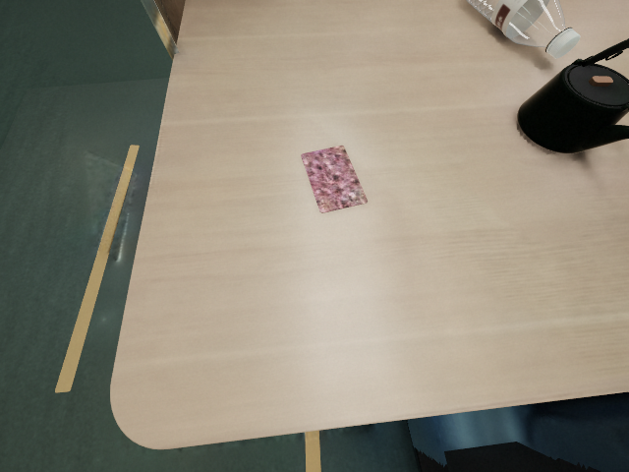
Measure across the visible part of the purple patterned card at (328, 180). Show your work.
True size: about 5.4 cm
Edges: (311, 186), (354, 171)
Size in the image = sqrt((354 - 311)^2 + (186 - 171)^2) = 46 px
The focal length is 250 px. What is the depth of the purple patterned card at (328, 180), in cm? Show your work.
Distance from the camera = focal length * true size / size in the image = 250 * 5.4 / 46 = 29.3 cm
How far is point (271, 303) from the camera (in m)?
0.233
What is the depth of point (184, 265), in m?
0.246
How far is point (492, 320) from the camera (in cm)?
23.1
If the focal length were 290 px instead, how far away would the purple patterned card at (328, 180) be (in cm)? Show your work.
Distance from the camera = focal length * true size / size in the image = 290 * 5.4 / 46 = 34.0 cm
